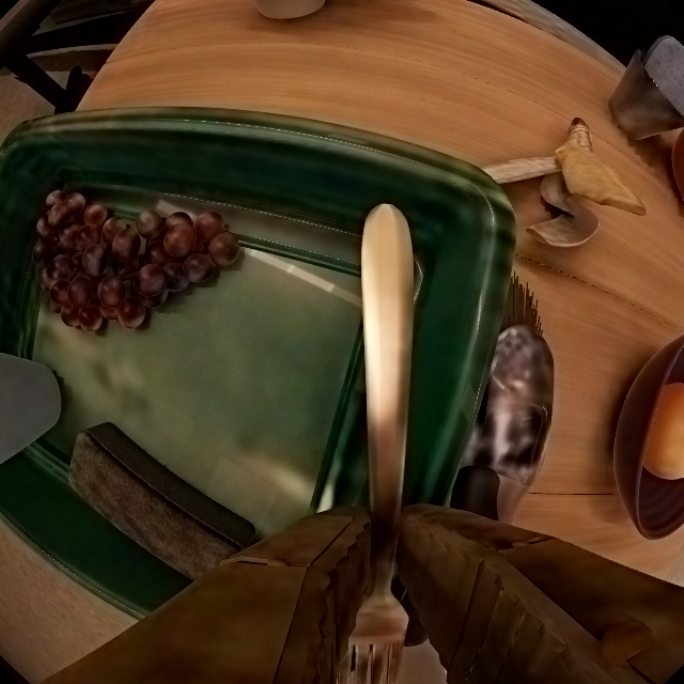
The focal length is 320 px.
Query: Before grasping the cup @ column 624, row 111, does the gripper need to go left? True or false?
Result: False
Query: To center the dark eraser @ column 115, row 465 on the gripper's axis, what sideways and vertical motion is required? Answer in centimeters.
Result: Left by 14.3 cm, down by 2.1 cm
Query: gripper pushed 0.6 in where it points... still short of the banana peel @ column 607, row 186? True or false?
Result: True
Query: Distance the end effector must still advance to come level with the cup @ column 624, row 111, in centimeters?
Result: 8.1 cm
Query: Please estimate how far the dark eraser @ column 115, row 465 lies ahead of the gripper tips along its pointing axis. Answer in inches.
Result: 2.5 in
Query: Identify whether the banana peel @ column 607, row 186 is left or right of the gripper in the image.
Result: Right
